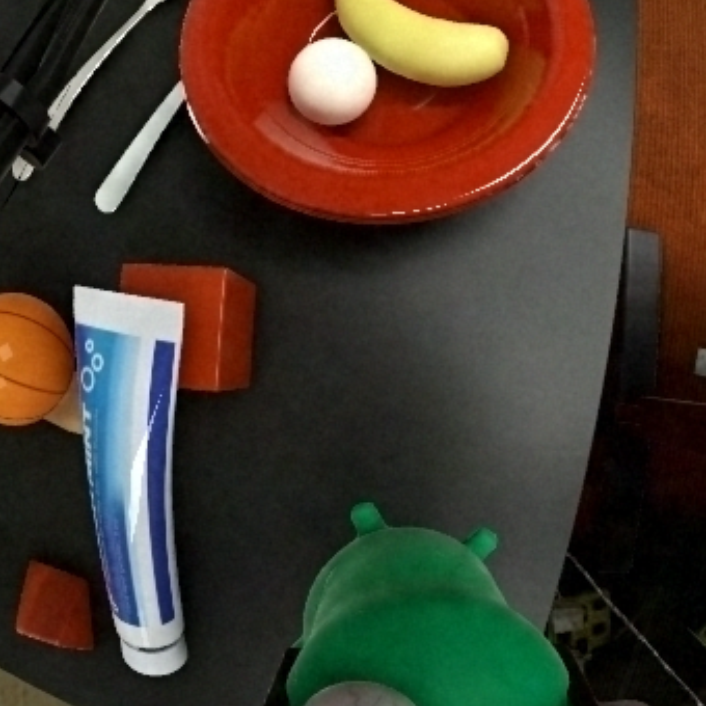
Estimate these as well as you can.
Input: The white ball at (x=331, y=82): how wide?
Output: 3.7 centimeters
